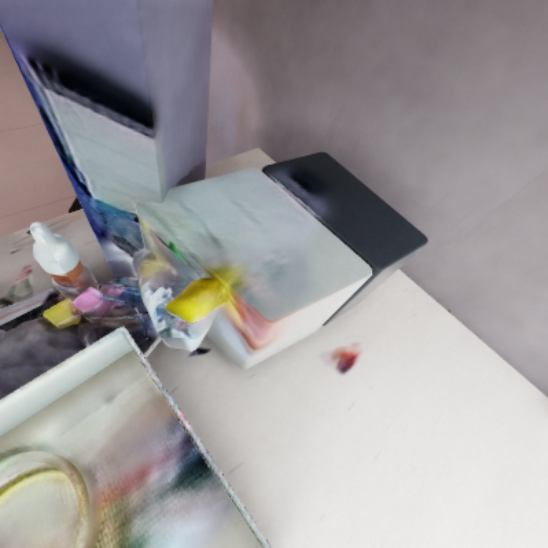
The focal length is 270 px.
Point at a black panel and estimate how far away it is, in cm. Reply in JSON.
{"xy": [305, 176], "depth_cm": 14.9}
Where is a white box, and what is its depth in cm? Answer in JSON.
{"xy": [236, 260], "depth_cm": 11.2}
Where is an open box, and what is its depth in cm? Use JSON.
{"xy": [168, 467], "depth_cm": 9.8}
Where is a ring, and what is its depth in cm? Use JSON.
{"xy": [83, 532], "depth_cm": 8.3}
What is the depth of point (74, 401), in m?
0.10
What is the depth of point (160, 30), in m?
0.08
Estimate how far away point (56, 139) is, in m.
0.10
